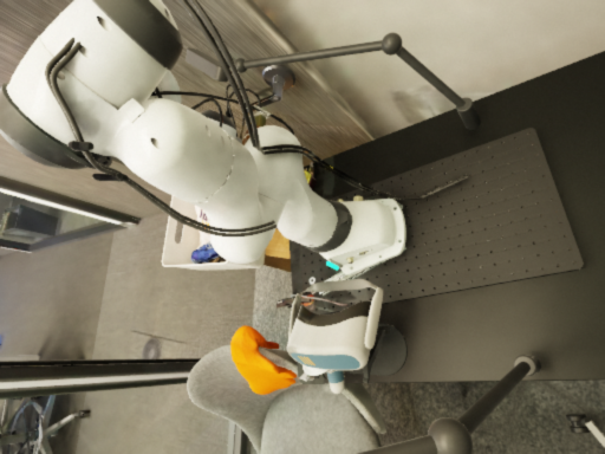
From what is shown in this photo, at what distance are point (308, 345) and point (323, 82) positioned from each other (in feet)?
2.458

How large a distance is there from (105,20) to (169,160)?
140 mm

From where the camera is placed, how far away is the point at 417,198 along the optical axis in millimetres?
865

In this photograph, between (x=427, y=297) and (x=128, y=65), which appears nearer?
(x=128, y=65)

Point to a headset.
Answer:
(344, 348)

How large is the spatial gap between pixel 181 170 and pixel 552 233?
678 mm

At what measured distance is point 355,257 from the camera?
34.45 inches

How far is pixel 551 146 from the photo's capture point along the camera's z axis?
0.763 metres

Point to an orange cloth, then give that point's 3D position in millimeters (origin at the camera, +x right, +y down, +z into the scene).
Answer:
(262, 371), at (-116, 423, 1098)

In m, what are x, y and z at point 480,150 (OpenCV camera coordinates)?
(0.393, -0.168, 0.831)

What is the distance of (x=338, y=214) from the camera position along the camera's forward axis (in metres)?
0.804

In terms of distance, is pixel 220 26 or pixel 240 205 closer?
pixel 240 205

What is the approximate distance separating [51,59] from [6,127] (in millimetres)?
86

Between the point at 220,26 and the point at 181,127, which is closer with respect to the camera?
the point at 181,127

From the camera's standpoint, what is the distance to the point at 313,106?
1184 mm

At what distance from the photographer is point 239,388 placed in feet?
4.059

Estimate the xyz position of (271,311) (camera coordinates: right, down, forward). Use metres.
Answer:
(-0.171, 0.461, 2.050)

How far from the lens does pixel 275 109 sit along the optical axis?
1.214m

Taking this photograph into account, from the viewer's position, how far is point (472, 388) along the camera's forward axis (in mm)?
1415
